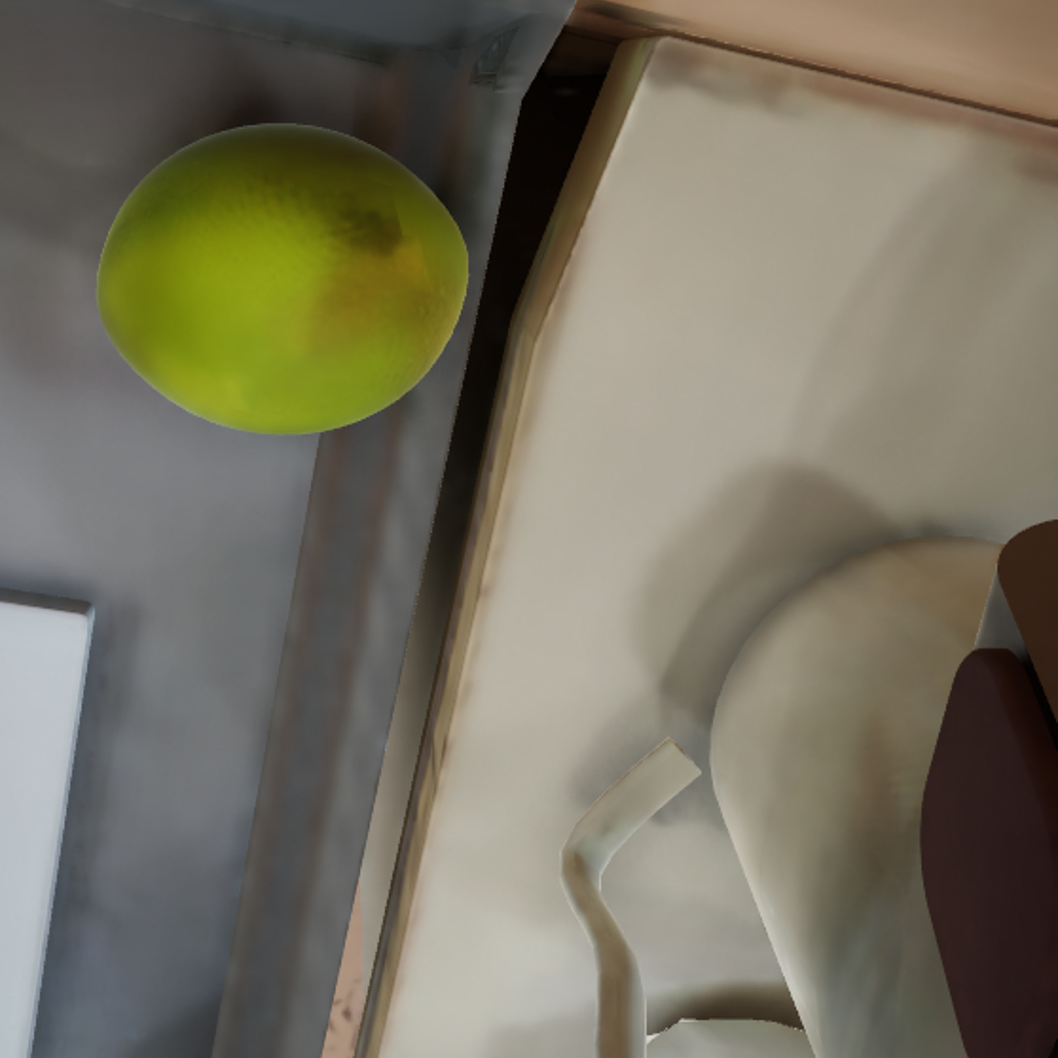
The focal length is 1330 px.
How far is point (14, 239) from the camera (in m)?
0.299
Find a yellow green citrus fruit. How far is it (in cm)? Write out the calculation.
Pixel: (253, 319)
Edge pixels: (125, 201), (437, 357)
Span in the image = √((437 - 125)² + (357 - 201)²) = 349 px
Physical span ≈ 6.6 cm
Depth = focal length · physical span / span in the image = 1330 · 6.6 / 349 = 25.2 cm
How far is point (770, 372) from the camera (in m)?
0.298
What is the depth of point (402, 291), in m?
0.248
